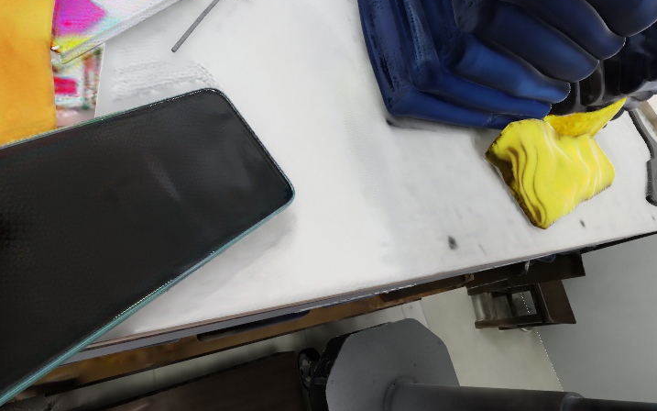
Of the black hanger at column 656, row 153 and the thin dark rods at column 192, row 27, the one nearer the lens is the thin dark rods.
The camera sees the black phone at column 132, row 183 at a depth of 0.13m.
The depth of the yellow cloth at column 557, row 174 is 0.33m.
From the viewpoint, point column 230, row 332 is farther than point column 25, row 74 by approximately 0.41m.
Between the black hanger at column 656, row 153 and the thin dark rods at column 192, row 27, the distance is 0.81m.
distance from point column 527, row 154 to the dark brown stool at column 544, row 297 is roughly 1.73m
